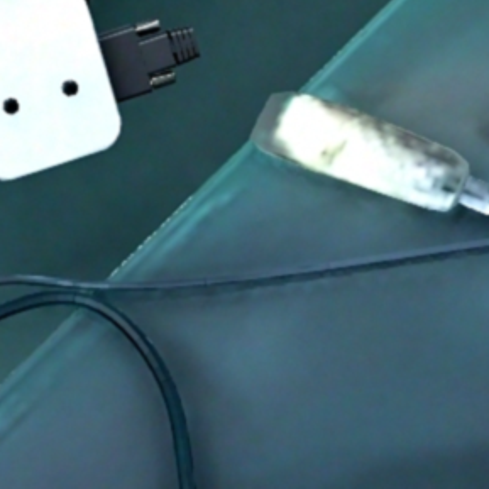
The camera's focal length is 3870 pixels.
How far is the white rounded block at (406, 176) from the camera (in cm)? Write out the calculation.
True size ≈ 1.9 cm
Edge pixels: (399, 199), (420, 137)
Apparent size = √((420 - 399)² + (199 - 137)²) = 65 px
Depth = focal length · true size / apparent size = 3870 · 1.9 / 65 = 113.1 cm
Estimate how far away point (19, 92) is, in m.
1.235
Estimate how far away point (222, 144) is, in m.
1.362
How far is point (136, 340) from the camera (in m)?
1.083
